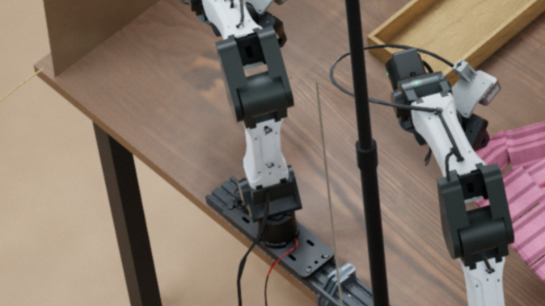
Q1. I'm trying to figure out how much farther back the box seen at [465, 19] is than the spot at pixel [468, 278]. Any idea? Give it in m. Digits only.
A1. 0.75

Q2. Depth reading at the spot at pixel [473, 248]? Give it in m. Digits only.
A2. 4.11

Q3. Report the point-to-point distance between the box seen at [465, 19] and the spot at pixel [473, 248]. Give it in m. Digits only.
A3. 0.88

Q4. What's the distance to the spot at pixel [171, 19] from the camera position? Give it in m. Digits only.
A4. 4.97

